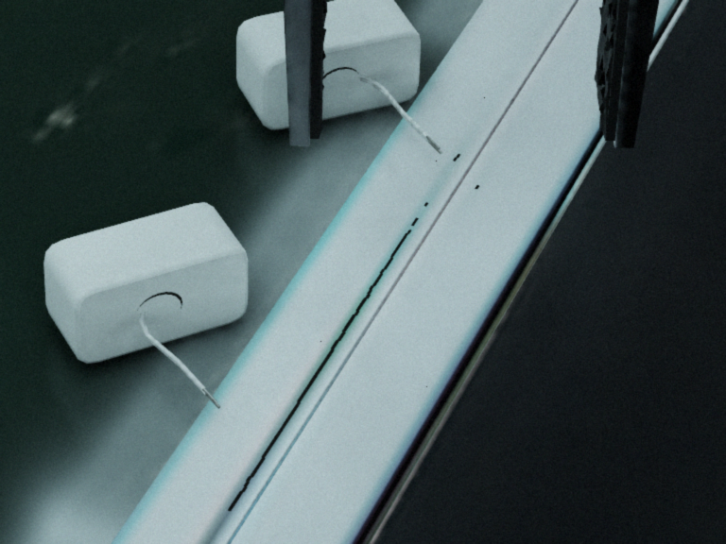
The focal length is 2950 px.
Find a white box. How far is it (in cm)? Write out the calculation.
Position in the image: (195, 258)
Opposite edges: (44, 260), (243, 314)
Size in pixels = √((243 − 44)² + (314 − 260)²) = 206 px
True size ≈ 4.4 cm
Distance from the camera = focal length × true size / size in pixels = 2950 × 4.4 / 206 = 63.0 cm
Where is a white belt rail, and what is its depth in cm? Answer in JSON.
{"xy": [547, 112], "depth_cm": 67.8}
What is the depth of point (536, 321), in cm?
62.5
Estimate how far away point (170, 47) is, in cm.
69.8
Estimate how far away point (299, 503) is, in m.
0.576
